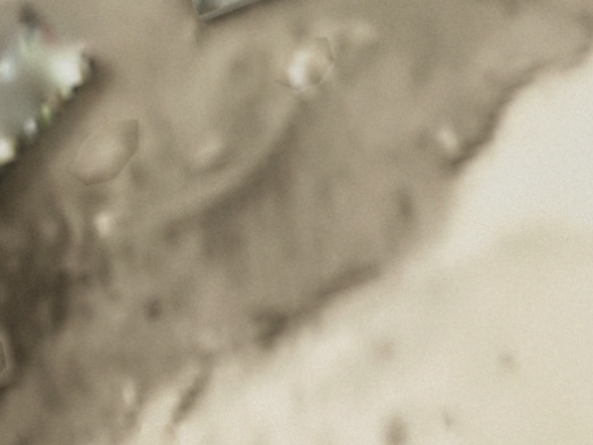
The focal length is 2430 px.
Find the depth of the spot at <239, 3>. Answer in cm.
84.0
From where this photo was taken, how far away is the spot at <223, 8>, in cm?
84.1
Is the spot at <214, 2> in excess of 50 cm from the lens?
yes
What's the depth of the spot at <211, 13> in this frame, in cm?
84.2
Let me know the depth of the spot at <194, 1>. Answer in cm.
84.3
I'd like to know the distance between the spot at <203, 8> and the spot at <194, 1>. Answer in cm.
0.4
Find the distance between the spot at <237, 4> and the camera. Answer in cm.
84.1
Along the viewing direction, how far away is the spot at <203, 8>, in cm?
84.1
